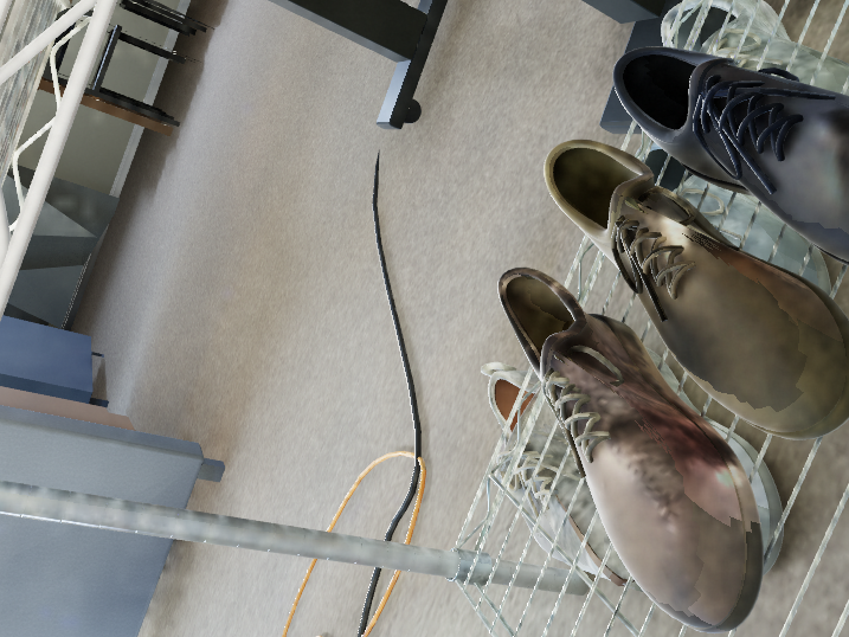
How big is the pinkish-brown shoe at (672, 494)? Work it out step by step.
Real size ≈ 22.5 cm
Edge pixels: (588, 313), (734, 628)
Size in pixels = √((734 - 588)² + (628 - 313)²) = 347 px
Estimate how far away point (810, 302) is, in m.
0.478
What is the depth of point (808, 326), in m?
0.461
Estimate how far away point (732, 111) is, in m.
0.485
